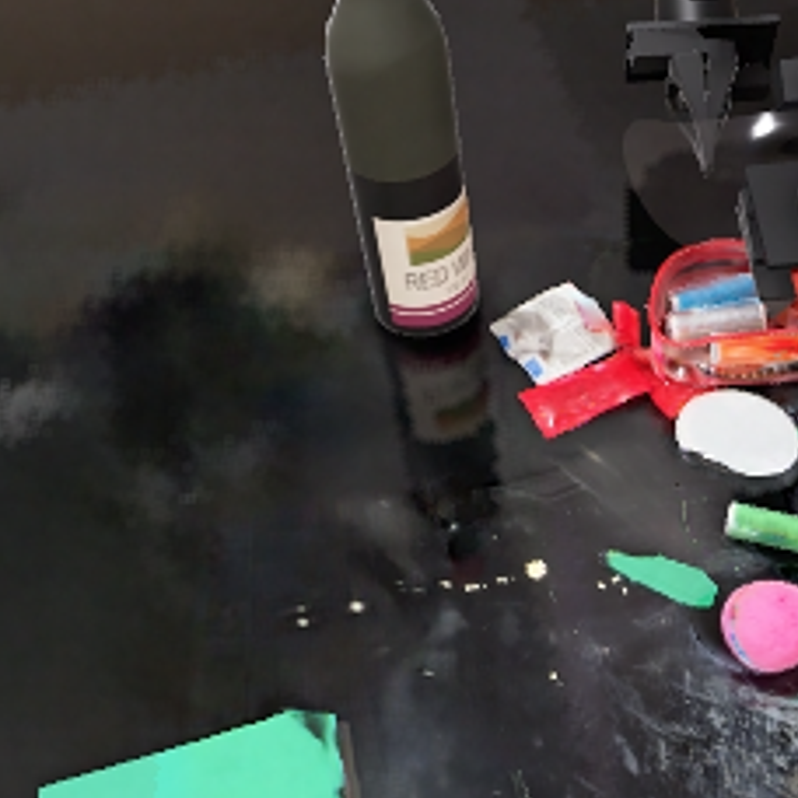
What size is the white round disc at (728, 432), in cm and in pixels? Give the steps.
Real size ≈ 6.6 cm
Opposite edges: (676, 432), (797, 432)
Apparent size = 797 - 676 = 121 px
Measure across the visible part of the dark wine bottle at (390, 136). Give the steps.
Real size ≈ 6.6 cm
Opposite edges: (343, 144), (458, 125)
Apparent size = √((458 - 343)² + (144 - 125)²) = 117 px
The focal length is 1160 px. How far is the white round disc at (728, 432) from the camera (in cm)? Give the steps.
Distance = focal length × real size / apparent size = 1160 × 6.6 / 121 = 63.3 cm
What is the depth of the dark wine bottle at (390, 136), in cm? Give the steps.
Distance = focal length × real size / apparent size = 1160 × 6.6 / 117 = 65.4 cm
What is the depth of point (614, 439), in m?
0.66
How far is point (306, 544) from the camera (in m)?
0.63
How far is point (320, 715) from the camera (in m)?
0.55
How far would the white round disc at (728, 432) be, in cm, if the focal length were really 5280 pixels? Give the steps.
Distance = focal length × real size / apparent size = 5280 × 6.6 / 121 = 288.0 cm
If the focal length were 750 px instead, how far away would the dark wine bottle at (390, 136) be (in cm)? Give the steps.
Distance = focal length × real size / apparent size = 750 × 6.6 / 117 = 42.3 cm
